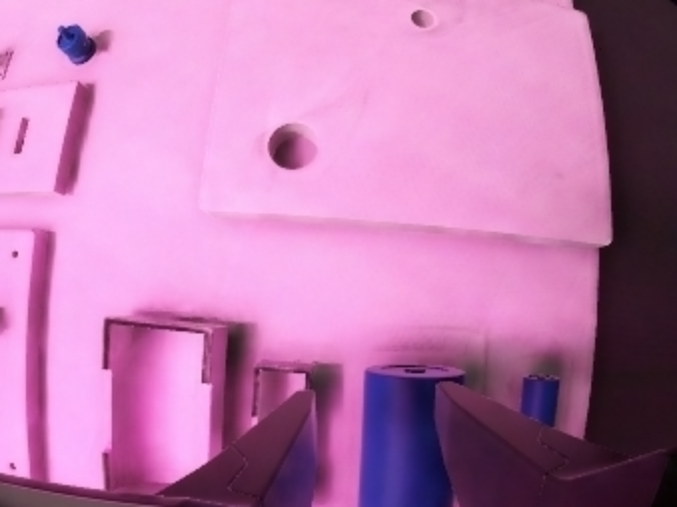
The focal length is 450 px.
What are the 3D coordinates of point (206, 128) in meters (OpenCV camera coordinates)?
(-0.051, -0.049, 0.165)

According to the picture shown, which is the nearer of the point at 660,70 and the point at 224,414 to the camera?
the point at 224,414

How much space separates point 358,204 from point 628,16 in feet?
0.62

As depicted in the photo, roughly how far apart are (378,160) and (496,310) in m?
0.07

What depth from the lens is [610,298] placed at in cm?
16.4

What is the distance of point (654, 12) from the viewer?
18.4cm

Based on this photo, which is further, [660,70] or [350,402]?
[660,70]

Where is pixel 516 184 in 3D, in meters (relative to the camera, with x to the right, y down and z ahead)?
(0.062, -0.025, 0.149)

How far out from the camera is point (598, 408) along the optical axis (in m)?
0.16

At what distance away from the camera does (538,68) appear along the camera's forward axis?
6.10 inches

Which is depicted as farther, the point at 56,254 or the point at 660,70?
the point at 660,70

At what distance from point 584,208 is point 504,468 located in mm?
117

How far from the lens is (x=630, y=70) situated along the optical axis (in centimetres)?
17.8

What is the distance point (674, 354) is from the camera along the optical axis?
161mm

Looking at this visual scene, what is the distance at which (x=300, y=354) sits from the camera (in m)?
0.15

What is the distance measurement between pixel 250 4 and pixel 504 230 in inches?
5.06

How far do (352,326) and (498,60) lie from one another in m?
0.12

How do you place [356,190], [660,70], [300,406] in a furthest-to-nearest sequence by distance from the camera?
[660,70]
[356,190]
[300,406]

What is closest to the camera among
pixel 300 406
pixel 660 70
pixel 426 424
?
pixel 300 406

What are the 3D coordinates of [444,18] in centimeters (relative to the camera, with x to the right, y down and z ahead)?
(4.1, -9.2, 15.7)

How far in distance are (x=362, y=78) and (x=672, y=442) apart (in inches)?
8.23

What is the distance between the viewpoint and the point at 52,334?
0.15m

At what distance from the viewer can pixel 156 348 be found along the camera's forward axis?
15.3 centimetres
